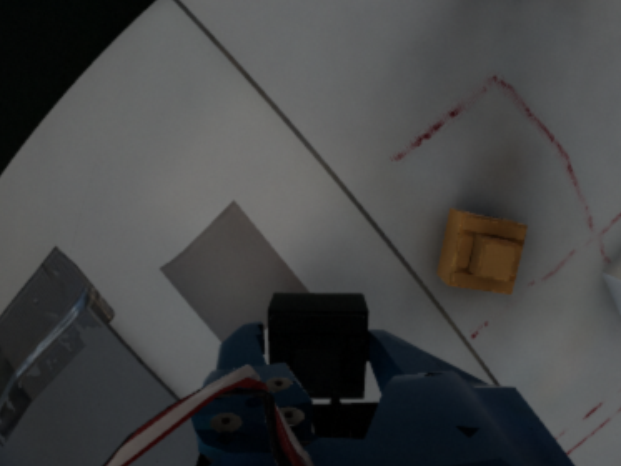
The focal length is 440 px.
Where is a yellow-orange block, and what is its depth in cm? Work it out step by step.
Location: (466, 250)
Opposite edges: (473, 289), (489, 214)
Span in the image = sqrt((489 - 473)^2 + (289 - 214)^2) = 77 px
Physical span ≈ 3.3 cm
Depth = focal length * physical span / span in the image = 440 * 3.3 / 77 = 18.9 cm
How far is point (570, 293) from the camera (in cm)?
20.2
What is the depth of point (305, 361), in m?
0.129
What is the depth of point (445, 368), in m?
0.110
